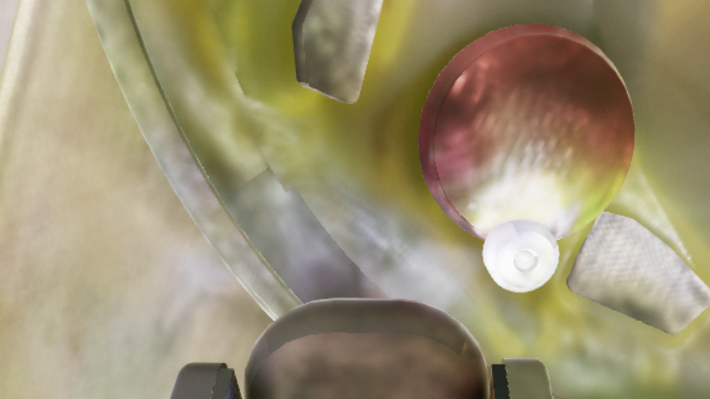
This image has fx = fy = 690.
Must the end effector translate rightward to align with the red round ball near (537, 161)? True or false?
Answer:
true
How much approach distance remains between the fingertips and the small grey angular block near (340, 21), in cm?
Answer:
7.1 cm
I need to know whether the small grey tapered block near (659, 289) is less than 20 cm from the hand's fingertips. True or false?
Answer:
true
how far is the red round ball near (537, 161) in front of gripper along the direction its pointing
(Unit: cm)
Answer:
5.0 cm
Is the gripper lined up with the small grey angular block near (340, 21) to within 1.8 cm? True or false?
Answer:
false
